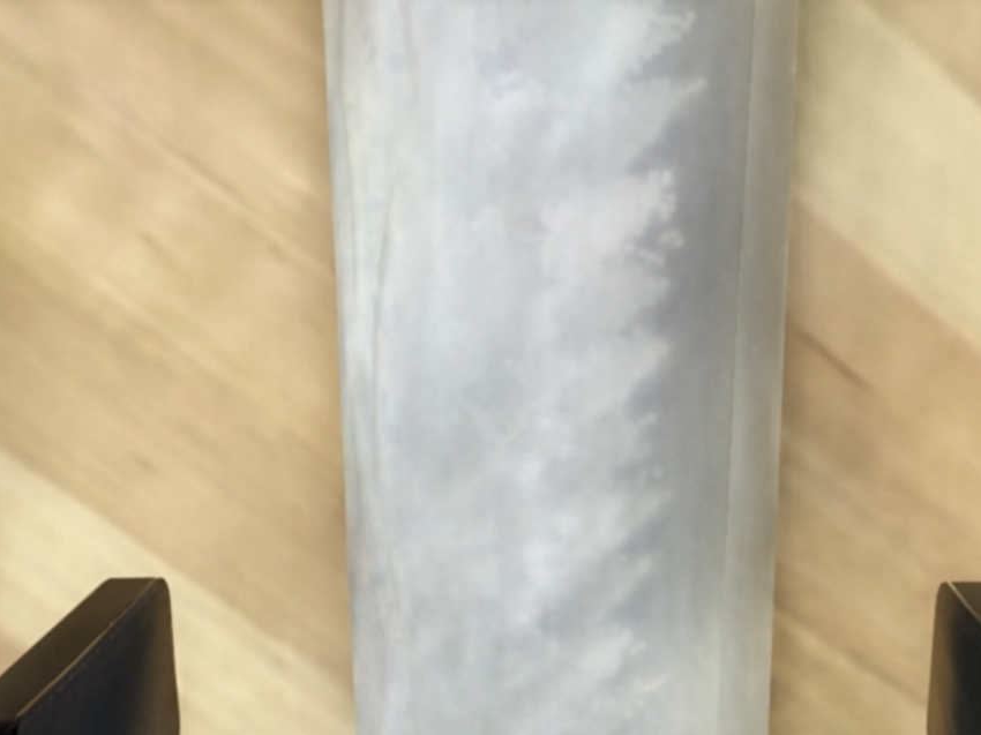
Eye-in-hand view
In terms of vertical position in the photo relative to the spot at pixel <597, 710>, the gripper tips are further up.
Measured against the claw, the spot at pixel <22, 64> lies left.
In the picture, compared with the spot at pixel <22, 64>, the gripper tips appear lower.
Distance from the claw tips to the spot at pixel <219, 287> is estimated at 3.0 inches.
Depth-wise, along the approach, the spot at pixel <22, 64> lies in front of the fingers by 1.6 inches.
